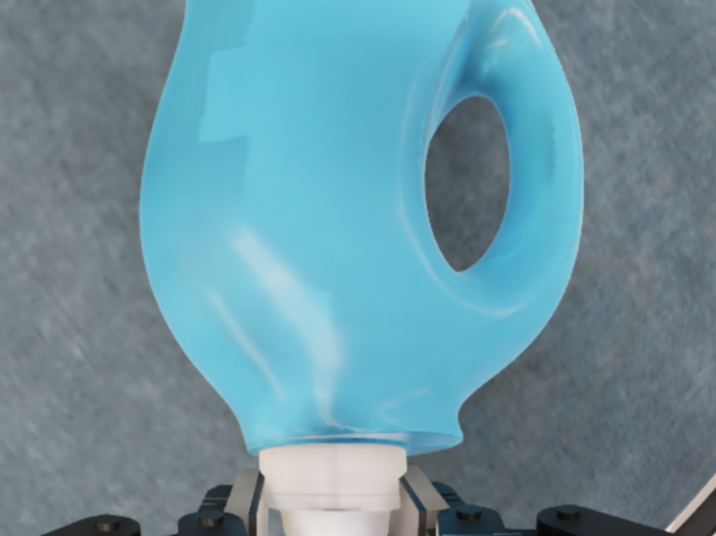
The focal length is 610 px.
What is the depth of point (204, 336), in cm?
13.8
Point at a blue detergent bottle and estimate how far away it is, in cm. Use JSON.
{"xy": [289, 148], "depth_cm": 14.8}
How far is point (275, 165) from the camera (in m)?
0.145
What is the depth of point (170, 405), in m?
0.294
